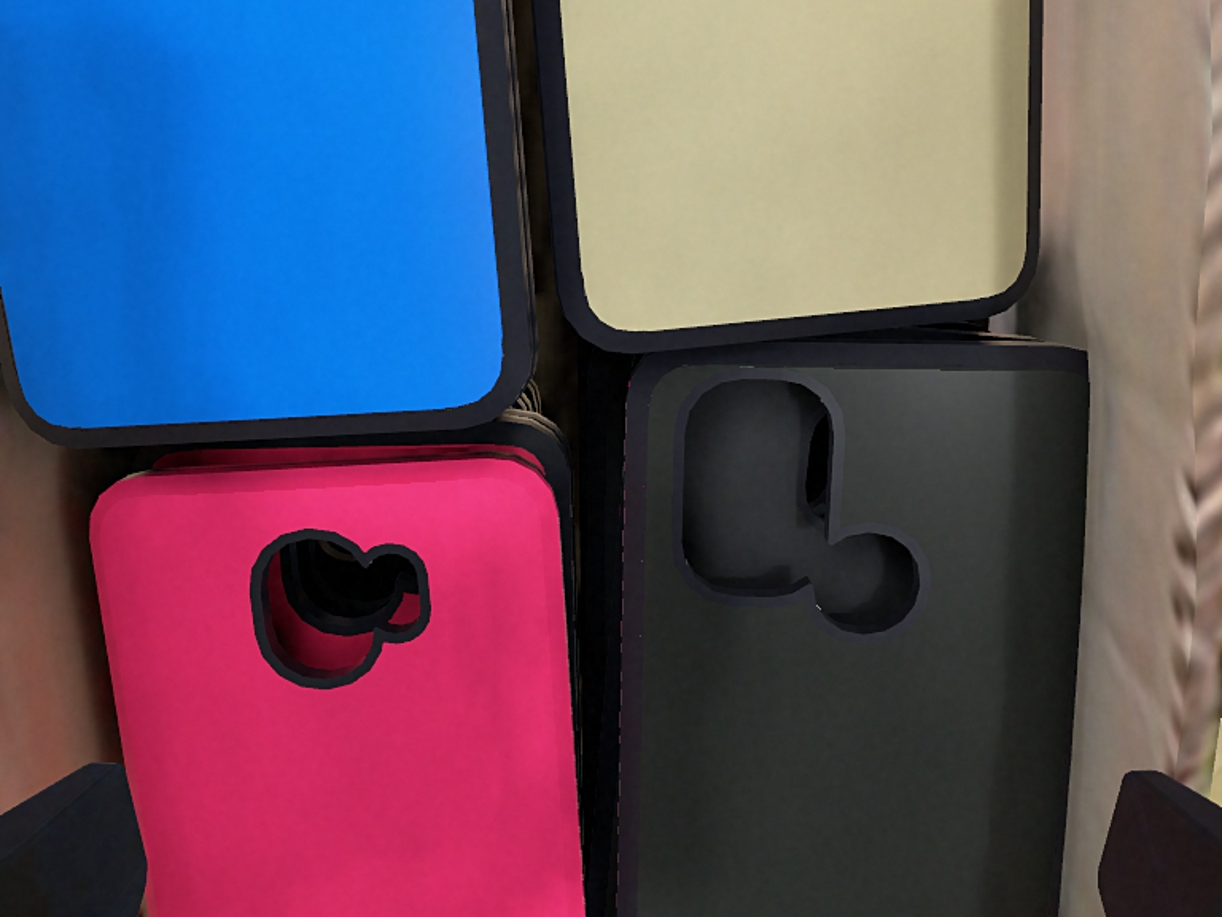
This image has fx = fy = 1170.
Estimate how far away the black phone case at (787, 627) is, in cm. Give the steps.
Actual size ~ 7.4 cm
Endpoints: (622, 625), (1078, 633)
Apparent size = sqrt((1078 - 622)**2 + (633 - 625)**2) = 456 px
Depth = focal length * actual size / apparent size = 1170 * 7.4 / 456 = 19.0 cm
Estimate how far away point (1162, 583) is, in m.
0.158
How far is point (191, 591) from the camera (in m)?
0.181
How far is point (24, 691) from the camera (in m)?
0.176
